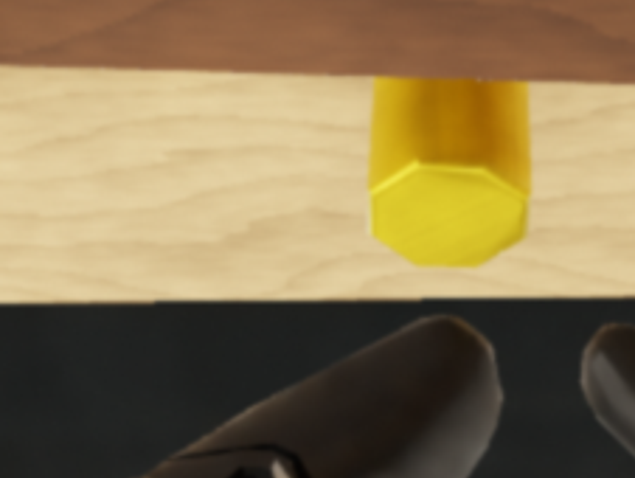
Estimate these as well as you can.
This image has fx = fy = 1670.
camera-to-spot at <316, 246> minus camera-to-spot at <397, 57> (centimetres)? 9 cm
Need the closer of the spot at <307, 389> and the spot at <313, 212> to the camera. the spot at <307, 389>
What's nearer the camera in this picture, the spot at <302, 21> or the spot at <214, 91>? the spot at <302, 21>
